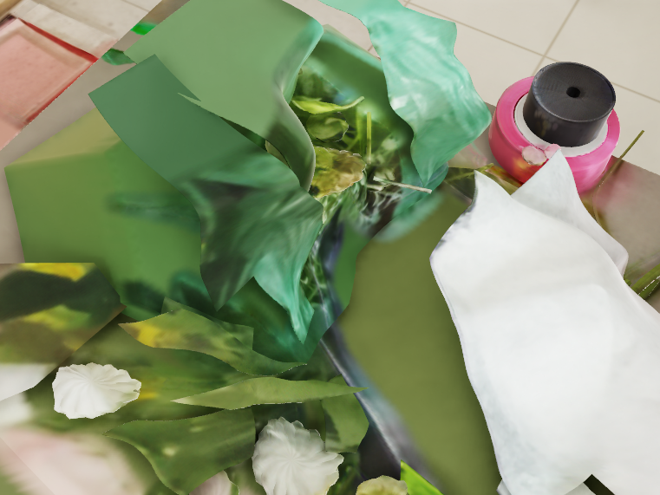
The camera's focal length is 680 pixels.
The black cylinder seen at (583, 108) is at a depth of 16 inches.
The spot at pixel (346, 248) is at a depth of 15 inches.
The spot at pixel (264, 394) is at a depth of 11 inches.
